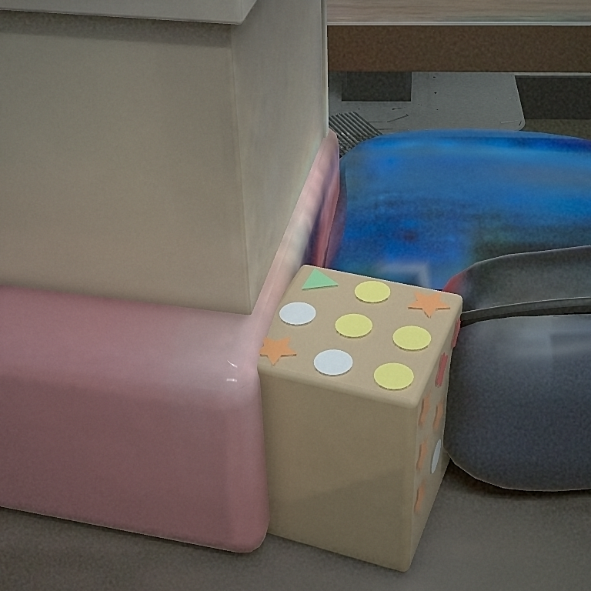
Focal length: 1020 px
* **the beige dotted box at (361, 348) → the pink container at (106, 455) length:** 0.087 m
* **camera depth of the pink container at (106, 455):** 0.317 m
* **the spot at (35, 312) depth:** 0.315 m
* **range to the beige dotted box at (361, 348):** 0.302 m
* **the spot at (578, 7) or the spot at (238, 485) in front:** the spot at (238, 485)
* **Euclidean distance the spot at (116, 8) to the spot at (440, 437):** 0.169 m
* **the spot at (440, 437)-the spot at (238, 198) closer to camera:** the spot at (238, 198)
